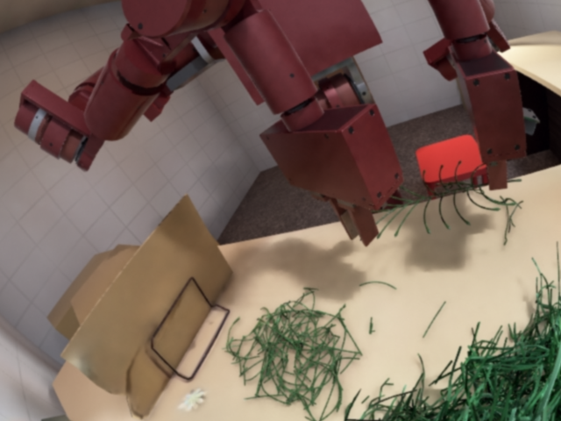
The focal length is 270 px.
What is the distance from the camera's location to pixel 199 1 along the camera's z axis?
11.6cm

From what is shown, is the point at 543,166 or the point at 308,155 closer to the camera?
the point at 308,155

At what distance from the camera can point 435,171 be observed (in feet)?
3.186

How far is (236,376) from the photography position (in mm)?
332

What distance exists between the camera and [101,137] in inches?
9.68

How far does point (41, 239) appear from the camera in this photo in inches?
47.58

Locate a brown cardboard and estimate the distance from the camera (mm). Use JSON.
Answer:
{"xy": [178, 239], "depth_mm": 413}

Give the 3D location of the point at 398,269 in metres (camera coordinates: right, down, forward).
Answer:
(0.165, 0.082, 0.342)

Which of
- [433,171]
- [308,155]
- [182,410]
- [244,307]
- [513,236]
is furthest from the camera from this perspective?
[433,171]

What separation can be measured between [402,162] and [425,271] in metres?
1.830

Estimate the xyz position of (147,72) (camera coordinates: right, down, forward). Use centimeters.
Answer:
(-11.1, -11.7, 18.5)

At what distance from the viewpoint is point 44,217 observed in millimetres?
1249

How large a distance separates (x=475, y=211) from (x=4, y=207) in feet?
6.890

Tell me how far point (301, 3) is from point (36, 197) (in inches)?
72.60

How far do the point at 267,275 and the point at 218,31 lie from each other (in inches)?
18.67

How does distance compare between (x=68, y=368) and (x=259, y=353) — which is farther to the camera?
(x=68, y=368)

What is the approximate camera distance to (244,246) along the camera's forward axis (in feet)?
1.986

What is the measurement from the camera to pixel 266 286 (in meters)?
0.461
